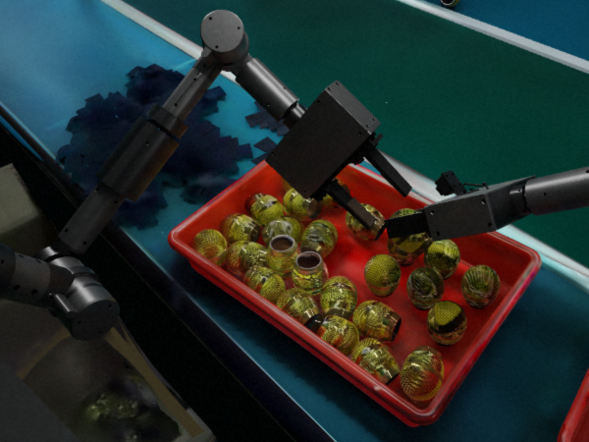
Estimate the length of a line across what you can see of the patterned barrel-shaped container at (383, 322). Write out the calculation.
Real size ~ 7.1 cm
Endpoints: (353, 315), (400, 327)
Apparent size = sqrt((400 - 353)**2 + (327 - 315)**2) = 49 px
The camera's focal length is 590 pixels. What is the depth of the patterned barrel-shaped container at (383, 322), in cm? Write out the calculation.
Depth = focal length * real size / apparent size = 590 * 7.1 / 49 = 85.5 cm
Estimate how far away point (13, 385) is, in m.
0.235
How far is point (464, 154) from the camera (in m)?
1.100
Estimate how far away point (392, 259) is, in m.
0.856
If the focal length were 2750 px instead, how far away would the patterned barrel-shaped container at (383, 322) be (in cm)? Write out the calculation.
Depth = focal length * real size / apparent size = 2750 * 7.1 / 49 = 398.5 cm
